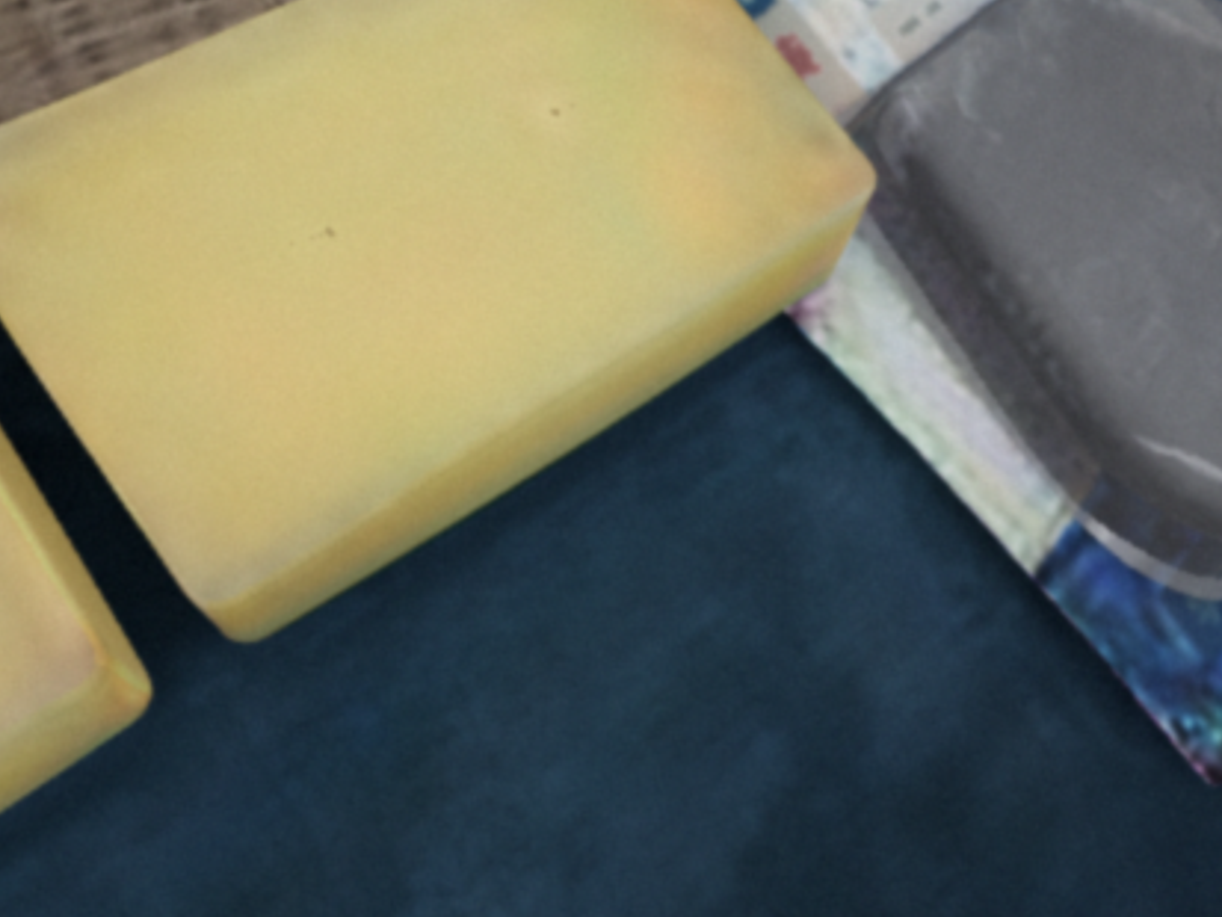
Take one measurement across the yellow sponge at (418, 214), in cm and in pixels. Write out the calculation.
Physical span ≈ 7.1 cm
Edges: (284, 6), (573, 455)
Span in the image = sqrt((573 - 284)^2 + (455 - 6)^2) = 534 px
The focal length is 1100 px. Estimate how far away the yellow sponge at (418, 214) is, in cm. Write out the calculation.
Distance from the camera = focal length * physical span / span in the image = 1100 * 7.1 / 534 = 14.6 cm
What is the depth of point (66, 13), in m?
0.549
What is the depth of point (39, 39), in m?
0.555
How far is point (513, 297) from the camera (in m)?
0.140
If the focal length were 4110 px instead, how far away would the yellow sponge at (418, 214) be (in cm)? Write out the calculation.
Distance from the camera = focal length * physical span / span in the image = 4110 * 7.1 / 534 = 54.6 cm
